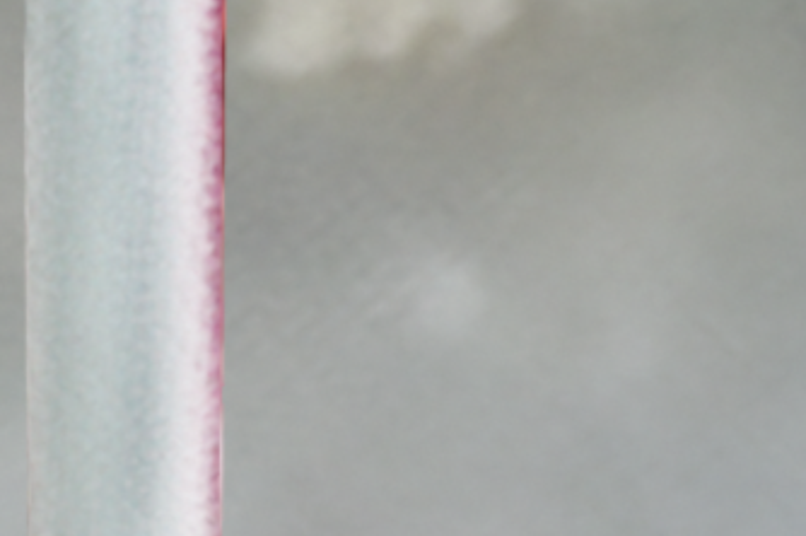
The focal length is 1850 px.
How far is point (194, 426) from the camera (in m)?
0.13
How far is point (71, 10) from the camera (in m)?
0.13
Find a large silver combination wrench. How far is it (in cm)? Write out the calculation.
Pixel: (92, 416)
Endpoints: (26, 318), (223, 318)
Span in the image = 223 - 26 = 197 px
True span: about 1.4 cm
Distance = focal length * true span / span in the image = 1850 * 1.4 / 197 = 13.1 cm
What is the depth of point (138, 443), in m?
0.13
